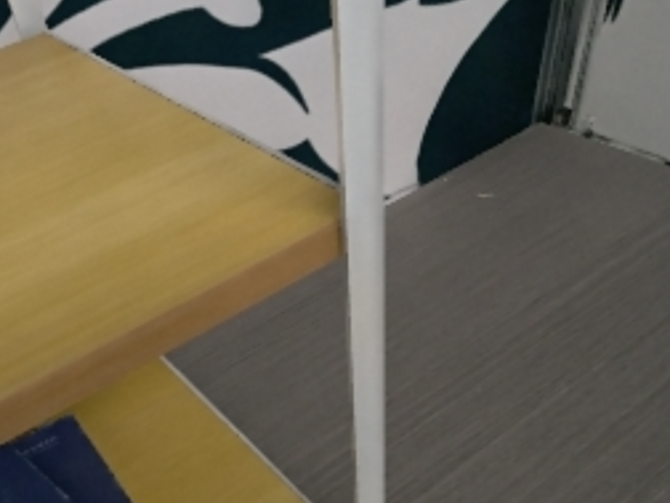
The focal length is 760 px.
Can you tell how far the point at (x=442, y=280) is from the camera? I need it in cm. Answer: about 51.7 cm
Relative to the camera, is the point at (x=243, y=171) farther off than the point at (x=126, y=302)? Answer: yes
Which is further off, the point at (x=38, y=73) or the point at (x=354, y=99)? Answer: the point at (x=38, y=73)
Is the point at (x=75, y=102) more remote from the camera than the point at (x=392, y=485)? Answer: no
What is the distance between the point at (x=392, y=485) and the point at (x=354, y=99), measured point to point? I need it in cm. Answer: about 25.5 cm
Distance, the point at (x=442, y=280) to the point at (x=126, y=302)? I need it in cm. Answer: about 36.8 cm
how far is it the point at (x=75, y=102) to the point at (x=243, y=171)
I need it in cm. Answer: about 8.3 cm
